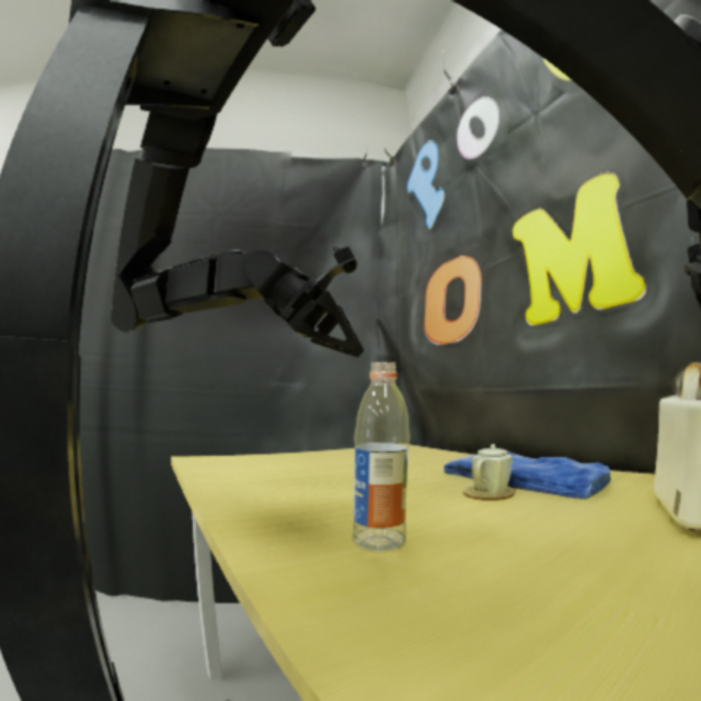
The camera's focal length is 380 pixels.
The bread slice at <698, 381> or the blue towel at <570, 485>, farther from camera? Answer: The farther one is the blue towel.
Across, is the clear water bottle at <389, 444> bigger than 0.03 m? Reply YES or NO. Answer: YES
